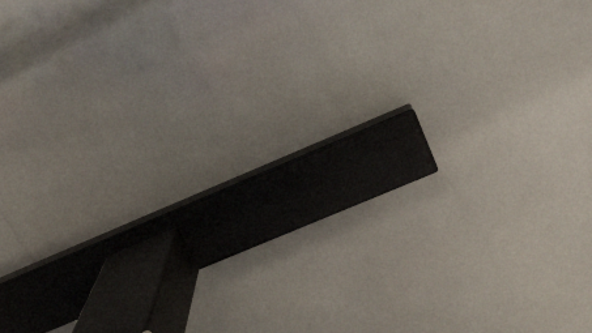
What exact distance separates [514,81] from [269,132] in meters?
0.24

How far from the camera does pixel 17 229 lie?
940mm

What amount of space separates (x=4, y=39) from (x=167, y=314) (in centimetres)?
32.6

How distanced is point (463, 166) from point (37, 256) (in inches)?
17.67

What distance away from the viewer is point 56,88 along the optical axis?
0.90 metres

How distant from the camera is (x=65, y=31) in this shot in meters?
0.88

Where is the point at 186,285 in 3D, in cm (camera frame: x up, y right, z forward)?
(-10.9, -10.1, 83.6)

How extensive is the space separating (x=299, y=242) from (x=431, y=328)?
6.81 inches

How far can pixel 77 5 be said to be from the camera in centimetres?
87.2

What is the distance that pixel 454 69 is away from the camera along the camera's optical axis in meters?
0.89

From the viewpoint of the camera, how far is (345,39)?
0.88 metres

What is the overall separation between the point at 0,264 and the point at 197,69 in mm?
298

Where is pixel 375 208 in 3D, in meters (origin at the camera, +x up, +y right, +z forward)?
(-0.043, 0.081, 0.935)

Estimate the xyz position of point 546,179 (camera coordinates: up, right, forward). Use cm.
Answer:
(-1.4, 25.1, 92.7)

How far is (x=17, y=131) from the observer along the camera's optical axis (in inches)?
35.79

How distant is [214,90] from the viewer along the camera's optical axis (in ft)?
2.95

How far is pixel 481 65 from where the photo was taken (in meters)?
0.89

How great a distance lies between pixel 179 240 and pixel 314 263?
15.5 centimetres
